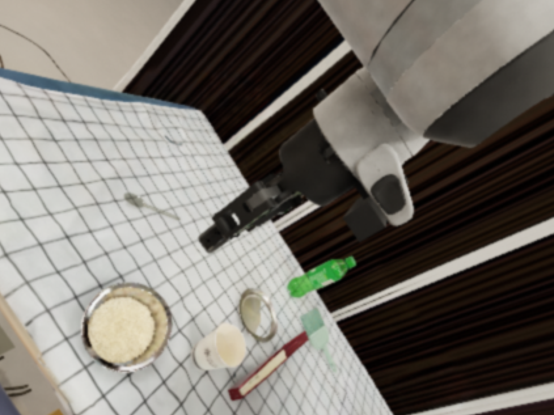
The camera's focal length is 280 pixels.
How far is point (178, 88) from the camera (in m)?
1.097
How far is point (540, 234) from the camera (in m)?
0.974
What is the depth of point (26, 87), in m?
0.536
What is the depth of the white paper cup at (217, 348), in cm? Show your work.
Actual size ≈ 7.3 cm
Edge pixels: (207, 335), (232, 367)
Apparent size = √((232 - 207)² + (367 - 335)²) = 41 px
Depth = focal length · actual size / apparent size = 280 · 7.3 / 41 = 49.9 cm
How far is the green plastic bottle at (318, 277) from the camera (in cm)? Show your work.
Actual size ≈ 20.2 cm
Edge pixels: (289, 292), (347, 263)
Apparent size = √((347 - 289)² + (292 - 263)²) = 65 px
Depth = focal length · actual size / apparent size = 280 · 20.2 / 65 = 87.0 cm
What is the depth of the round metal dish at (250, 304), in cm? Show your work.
Actual size ≈ 13.6 cm
Edge pixels: (245, 290), (270, 340)
Apparent size = √((270 - 245)² + (340 - 290)²) = 56 px
Depth = focal length · actual size / apparent size = 280 · 13.6 / 56 = 68.0 cm
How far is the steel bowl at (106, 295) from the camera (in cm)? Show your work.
Actual size ≈ 13.1 cm
Edge pixels: (87, 307), (166, 347)
Apparent size = √((166 - 87)² + (347 - 307)²) = 89 px
Depth = focal length · actual size / apparent size = 280 · 13.1 / 89 = 41.2 cm
